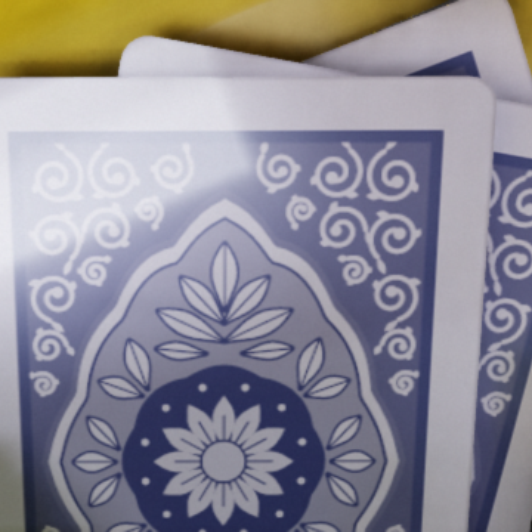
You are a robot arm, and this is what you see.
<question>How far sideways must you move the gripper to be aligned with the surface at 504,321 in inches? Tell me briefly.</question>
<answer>Probably 1.3 in right.</answer>
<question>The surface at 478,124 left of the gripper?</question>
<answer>no</answer>
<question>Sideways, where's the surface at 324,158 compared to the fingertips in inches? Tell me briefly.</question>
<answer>0.5 in right, approximately.</answer>
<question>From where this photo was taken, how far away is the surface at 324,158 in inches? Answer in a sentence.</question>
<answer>It's about 4.0 in away.</answer>
